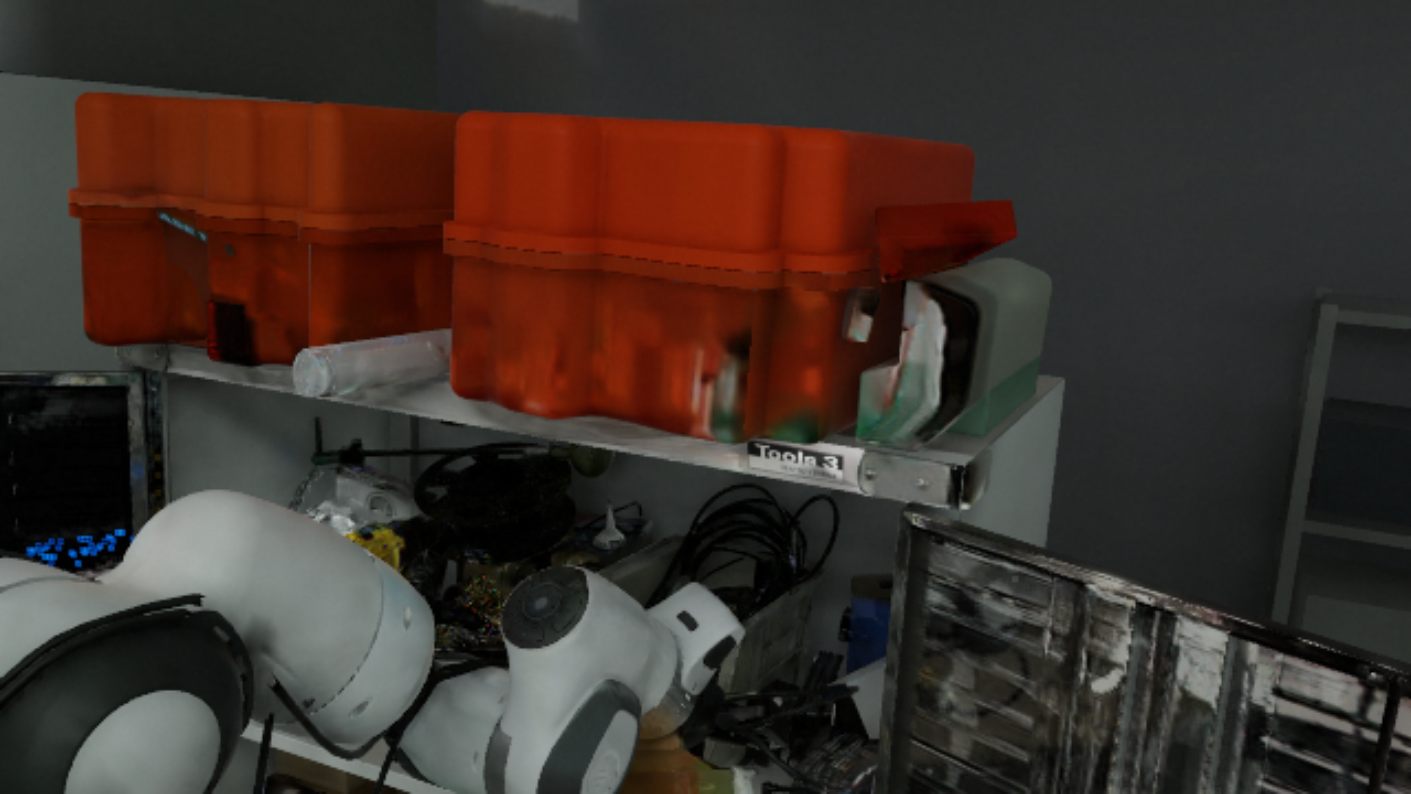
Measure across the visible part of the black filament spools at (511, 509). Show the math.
True span ~ 19.8 cm
Endpoints: (418, 509), (575, 509)
Apparent span = 575 - 418 = 157 px
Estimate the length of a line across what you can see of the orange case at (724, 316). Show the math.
True span ~ 24.0 cm
Endpoints: (717, 443), (737, 123)
Apparent span = sqrt((737 - 717)**2 + (443 - 123)**2) = 321 px
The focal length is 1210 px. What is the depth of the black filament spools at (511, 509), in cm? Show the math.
Distance from the camera = focal length * true span / apparent span = 1210 * 19.8 / 157 = 152.6 cm
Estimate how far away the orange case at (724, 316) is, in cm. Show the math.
Distance from the camera = focal length * true span / apparent span = 1210 * 24.0 / 321 = 90.5 cm
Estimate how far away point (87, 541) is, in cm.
130.1
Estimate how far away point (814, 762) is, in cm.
116.0
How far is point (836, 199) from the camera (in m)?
0.90
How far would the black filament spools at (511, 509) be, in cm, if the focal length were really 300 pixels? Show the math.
Distance from the camera = focal length * true span / apparent span = 300 * 19.8 / 157 = 37.8 cm
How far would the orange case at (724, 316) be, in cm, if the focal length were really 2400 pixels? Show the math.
Distance from the camera = focal length * true span / apparent span = 2400 * 24.0 / 321 = 179.4 cm
